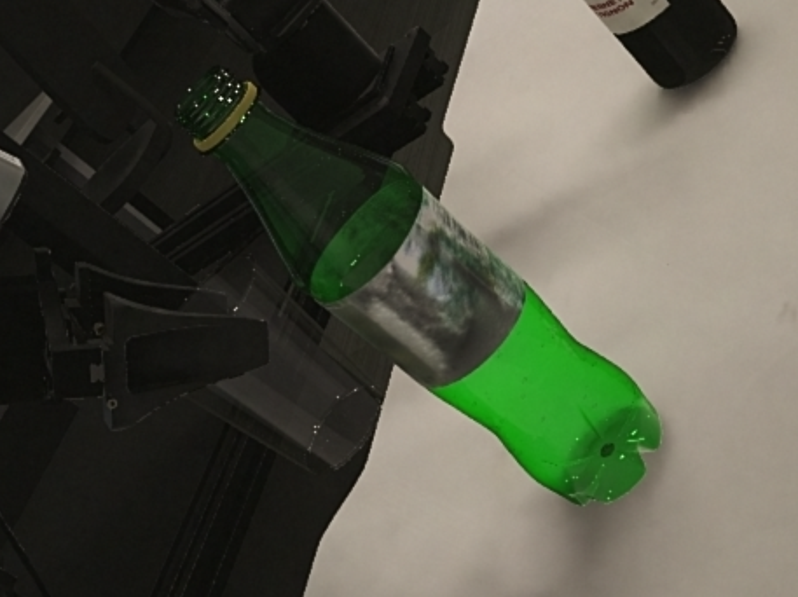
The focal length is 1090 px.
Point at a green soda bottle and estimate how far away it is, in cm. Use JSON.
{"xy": [584, 423], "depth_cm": 45.2}
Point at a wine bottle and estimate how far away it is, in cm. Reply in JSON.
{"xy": [641, 7], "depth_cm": 62.7}
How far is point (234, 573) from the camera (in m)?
0.992
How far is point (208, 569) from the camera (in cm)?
78.5
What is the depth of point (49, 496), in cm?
107.8
